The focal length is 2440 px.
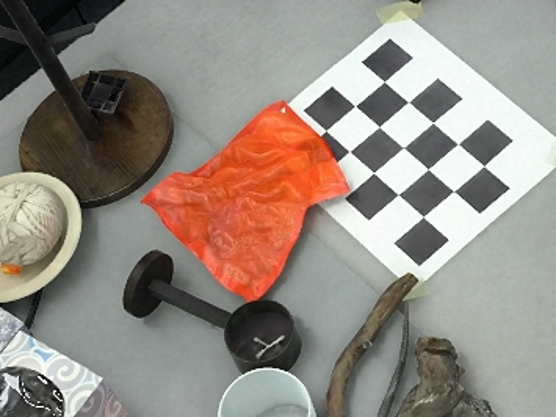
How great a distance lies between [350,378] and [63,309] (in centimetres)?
33.0

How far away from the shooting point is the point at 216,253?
2468 mm

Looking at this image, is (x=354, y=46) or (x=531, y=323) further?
(x=354, y=46)

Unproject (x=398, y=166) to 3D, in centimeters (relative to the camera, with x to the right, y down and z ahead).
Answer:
(12.3, -4.2, 248.6)

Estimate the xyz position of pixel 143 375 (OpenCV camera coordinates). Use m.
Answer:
(-0.134, 0.166, 2.432)

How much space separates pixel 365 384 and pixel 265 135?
1.063 feet

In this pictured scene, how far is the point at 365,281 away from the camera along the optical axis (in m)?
2.42

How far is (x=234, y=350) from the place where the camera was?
2396 millimetres

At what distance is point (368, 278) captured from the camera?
2425 millimetres

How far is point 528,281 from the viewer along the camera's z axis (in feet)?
7.77

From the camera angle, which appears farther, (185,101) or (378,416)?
(185,101)

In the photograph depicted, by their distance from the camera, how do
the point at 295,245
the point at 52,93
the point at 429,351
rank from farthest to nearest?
the point at 52,93, the point at 295,245, the point at 429,351

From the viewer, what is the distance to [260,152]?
2524 millimetres

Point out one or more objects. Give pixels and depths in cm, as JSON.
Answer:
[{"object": "dark stand", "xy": [127, 163], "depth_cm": 256.5}, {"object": "orange red cloth", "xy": [249, 253], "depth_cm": 245.1}]

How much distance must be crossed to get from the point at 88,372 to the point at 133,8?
1.852 ft

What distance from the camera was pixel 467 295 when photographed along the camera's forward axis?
7.808 feet

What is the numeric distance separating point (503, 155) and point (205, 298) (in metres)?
0.33

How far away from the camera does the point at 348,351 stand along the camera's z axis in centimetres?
235.3
